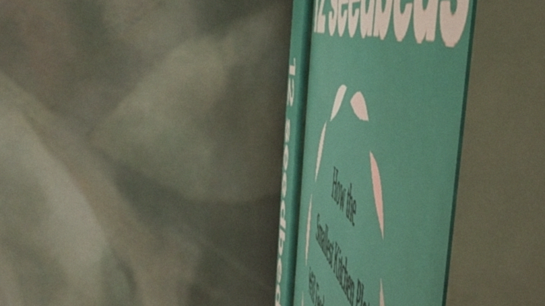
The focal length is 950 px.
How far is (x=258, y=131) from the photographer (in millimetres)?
334

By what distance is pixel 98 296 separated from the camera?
1.113 ft

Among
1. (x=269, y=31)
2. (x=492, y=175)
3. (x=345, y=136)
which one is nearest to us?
(x=345, y=136)

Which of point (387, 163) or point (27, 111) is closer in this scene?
point (387, 163)

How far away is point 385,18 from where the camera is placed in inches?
6.85

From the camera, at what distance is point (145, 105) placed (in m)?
0.32

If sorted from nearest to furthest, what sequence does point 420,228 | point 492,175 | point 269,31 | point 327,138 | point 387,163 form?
1. point 420,228
2. point 387,163
3. point 327,138
4. point 492,175
5. point 269,31

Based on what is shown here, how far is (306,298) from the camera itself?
0.868 ft

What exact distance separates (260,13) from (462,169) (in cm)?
8.5

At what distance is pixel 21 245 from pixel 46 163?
0.03 metres

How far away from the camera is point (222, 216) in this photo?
0.34m

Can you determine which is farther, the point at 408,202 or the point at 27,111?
the point at 27,111

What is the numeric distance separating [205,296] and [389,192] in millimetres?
192

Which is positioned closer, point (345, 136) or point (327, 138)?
point (345, 136)

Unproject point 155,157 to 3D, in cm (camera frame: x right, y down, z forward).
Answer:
(-4.0, 0.1, 32.5)

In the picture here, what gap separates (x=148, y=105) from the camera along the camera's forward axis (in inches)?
12.77

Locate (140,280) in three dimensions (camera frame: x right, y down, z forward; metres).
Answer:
(-0.048, 0.046, 0.343)

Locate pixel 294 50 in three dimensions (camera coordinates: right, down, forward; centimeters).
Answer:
(0.7, -3.1, 29.2)

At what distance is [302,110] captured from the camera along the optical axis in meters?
0.29

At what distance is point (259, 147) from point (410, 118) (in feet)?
0.62

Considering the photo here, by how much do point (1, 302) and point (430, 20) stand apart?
24.2cm

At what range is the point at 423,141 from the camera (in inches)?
5.49

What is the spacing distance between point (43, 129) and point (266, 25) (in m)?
0.08
